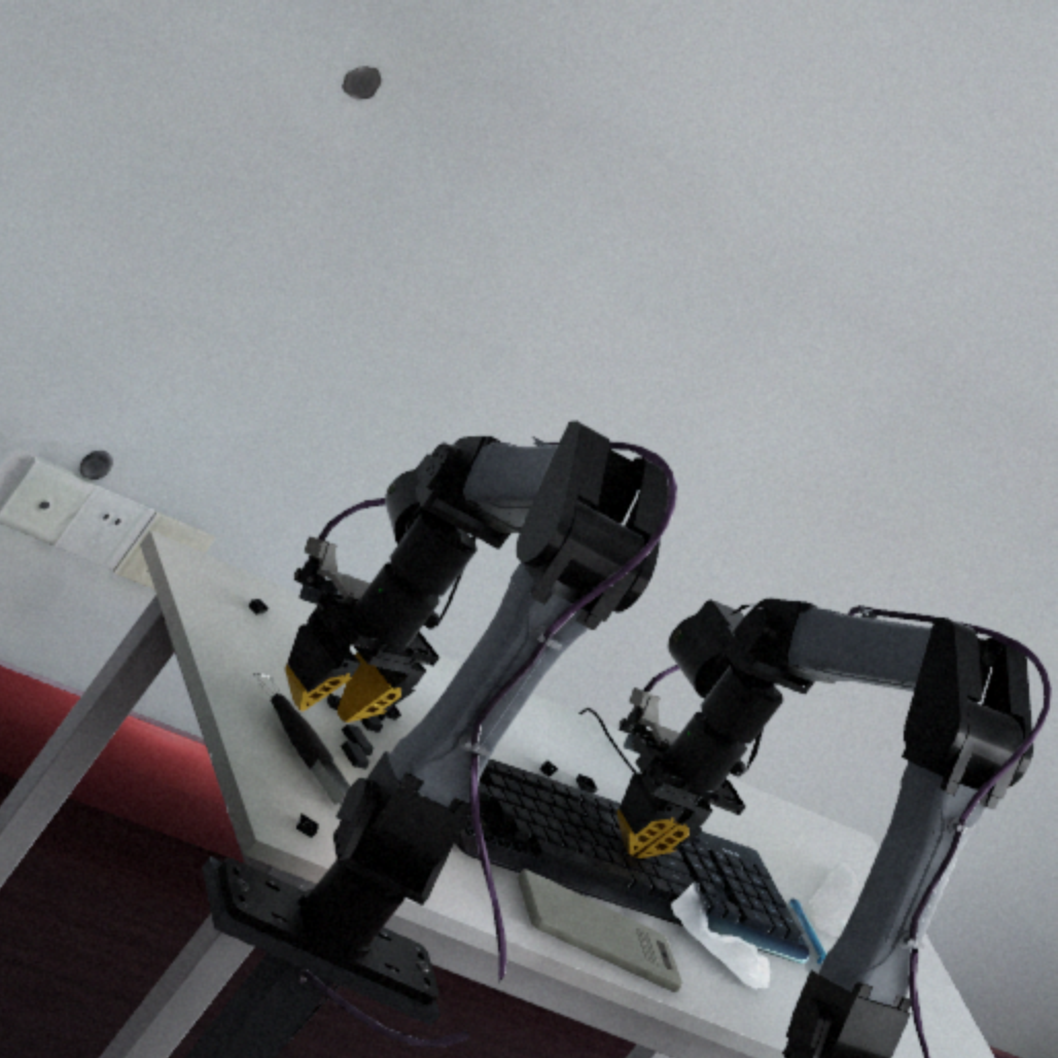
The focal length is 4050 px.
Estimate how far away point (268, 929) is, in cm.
317.7
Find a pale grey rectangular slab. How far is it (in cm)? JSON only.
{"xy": [571, 917], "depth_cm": 350.6}
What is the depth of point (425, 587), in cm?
338.0
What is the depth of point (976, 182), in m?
4.587
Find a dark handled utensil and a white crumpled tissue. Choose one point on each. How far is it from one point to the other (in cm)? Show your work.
Dark handled utensil: at (309, 744), depth ≈ 345.5 cm
White crumpled tissue: at (752, 966), depth ≈ 362.3 cm
Offset in the image plane ≈ 44.8 cm
Depth offset = 362.3 - 345.5 = 16.8 cm
Total distance = √(offset in the image plane² + depth offset²) = √(44.8² + 16.8²) = 47.8 cm
